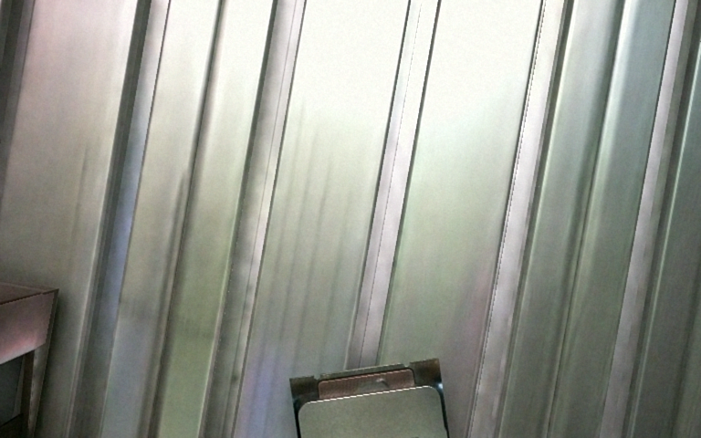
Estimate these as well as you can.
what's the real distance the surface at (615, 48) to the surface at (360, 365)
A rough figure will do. approx 13 cm
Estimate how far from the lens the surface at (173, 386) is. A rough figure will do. It's about 17 cm away.
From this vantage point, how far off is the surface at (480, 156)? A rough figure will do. 17 cm from the camera.
